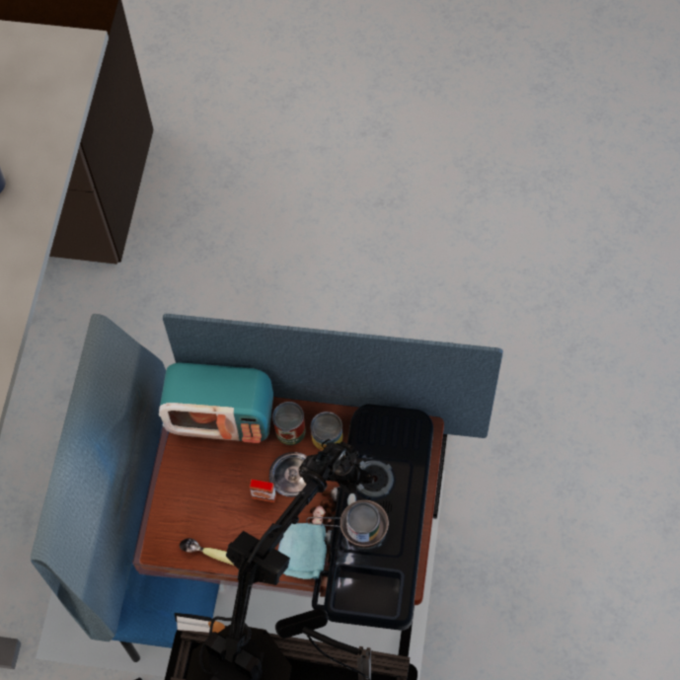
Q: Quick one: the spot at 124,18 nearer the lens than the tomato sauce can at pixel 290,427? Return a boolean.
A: false
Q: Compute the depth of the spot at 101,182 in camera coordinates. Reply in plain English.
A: Looking through the camera, the spot at 101,182 is about 3.61 m away.
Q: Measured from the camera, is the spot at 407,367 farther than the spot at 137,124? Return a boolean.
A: false
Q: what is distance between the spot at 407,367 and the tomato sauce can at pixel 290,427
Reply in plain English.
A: Straight-line distance, the spot at 407,367 to the tomato sauce can at pixel 290,427: 0.28 m.
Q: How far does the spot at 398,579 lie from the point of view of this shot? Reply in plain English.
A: Judging by eye, the spot at 398,579 is 2.75 m from the camera.
